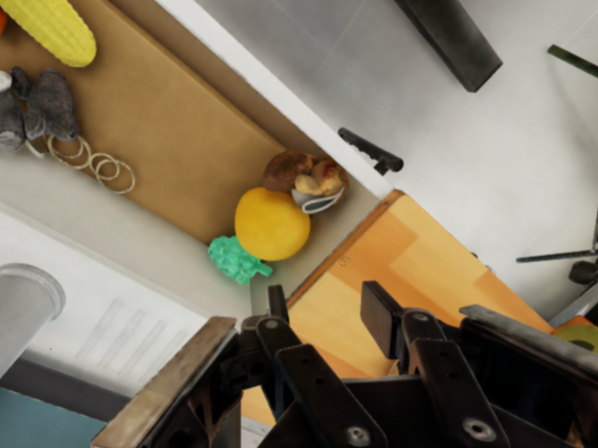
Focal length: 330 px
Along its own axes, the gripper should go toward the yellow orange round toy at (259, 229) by 30 millimeters to the left and 10 millimeters up.
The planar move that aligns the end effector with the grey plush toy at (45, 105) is 185 millimeters to the left and 101 millimeters up.
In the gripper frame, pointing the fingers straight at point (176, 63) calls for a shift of 90 millimeters to the left and 130 millimeters up.
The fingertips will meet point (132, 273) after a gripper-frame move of 123 millimeters to the left, 15 millimeters down and 76 millimeters forward.
